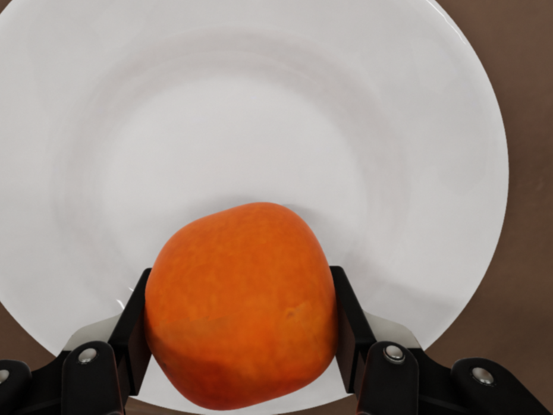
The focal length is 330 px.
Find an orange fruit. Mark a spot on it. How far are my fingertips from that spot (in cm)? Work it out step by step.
Where the fingertips would meet: pixel (243, 278), depth ~ 13.4 cm
Orange fruit: pixel (262, 310), depth ~ 9.1 cm
Forward = object depth - fingertip depth = 9.1 - 13.4 = -4.3 cm
Right of the fingertips ~ 0.6 cm
Down from the fingertips ~ -0.3 cm
Total distance = sqrt(forward**2 + right**2 + down**2) = sqrt((-4.3)**2 + 0.6**2 + (-0.3)**2) = 4.4 cm
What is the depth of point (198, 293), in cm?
9.5
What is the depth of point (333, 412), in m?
0.23
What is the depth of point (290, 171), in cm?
15.3
